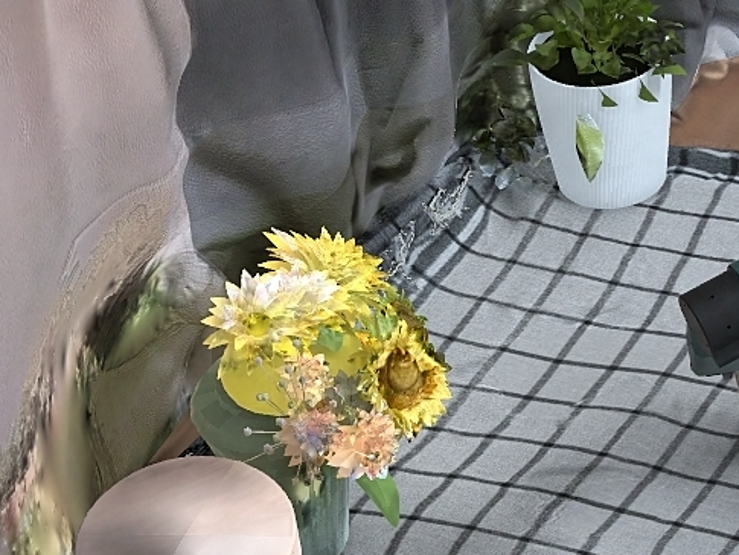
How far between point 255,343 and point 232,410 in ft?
0.283

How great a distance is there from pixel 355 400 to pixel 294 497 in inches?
5.41

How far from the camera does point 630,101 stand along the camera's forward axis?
285.2cm

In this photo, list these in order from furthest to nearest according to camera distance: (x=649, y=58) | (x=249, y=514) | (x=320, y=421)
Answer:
1. (x=649, y=58)
2. (x=320, y=421)
3. (x=249, y=514)

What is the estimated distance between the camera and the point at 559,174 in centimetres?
295.2

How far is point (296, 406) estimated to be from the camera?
7.802 feet

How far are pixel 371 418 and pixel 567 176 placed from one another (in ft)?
2.016

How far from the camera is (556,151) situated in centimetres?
292.4

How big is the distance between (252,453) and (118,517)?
248 millimetres

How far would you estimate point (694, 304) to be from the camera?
7.452 feet

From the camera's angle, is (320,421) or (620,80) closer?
(320,421)

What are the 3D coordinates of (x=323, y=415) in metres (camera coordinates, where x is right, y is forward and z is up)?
(-0.037, 2.361, -0.111)

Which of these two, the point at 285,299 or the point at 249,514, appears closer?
the point at 249,514

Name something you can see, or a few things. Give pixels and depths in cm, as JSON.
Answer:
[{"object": "white flower pot", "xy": [616, 96], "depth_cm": 284.4}, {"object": "sunflower vase", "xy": [247, 409], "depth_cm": 246.4}]

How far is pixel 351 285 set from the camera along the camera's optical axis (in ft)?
8.160

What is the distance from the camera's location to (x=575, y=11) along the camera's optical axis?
2.812 meters

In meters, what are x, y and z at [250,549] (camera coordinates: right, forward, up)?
(-0.088, 2.187, -0.202)

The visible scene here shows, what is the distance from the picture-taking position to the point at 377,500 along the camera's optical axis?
248.0cm
